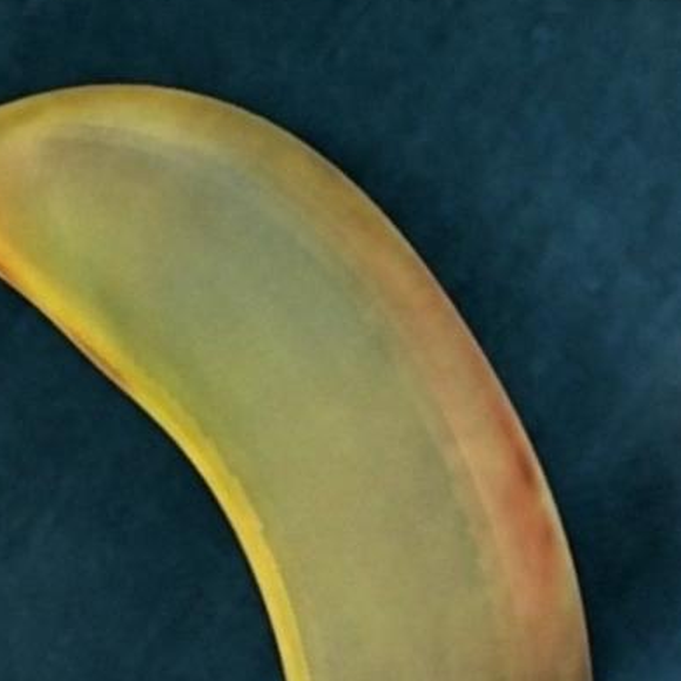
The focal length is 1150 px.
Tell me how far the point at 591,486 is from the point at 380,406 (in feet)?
0.190

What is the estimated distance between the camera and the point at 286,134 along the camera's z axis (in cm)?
13.2

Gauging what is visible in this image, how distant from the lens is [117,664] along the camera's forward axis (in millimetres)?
172

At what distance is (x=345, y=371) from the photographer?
0.118 meters

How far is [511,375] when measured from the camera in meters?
0.163

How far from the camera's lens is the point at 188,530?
0.169 meters

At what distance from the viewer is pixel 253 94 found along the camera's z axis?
16.2 centimetres

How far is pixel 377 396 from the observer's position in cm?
11.8

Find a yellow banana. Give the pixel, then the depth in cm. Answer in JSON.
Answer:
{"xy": [303, 302], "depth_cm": 11.9}

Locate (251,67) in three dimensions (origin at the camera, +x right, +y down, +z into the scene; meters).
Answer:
(-0.012, -0.037, 0.161)

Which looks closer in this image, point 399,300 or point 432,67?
point 399,300

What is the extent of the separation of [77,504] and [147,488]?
0.010 meters

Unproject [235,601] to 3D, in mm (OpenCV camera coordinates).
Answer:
(-15, 39, 169)

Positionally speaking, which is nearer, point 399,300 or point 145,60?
point 399,300

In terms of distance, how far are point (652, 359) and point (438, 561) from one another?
0.060 metres

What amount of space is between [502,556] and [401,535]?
12mm

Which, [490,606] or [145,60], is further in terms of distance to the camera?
[145,60]

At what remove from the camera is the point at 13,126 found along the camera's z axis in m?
0.131
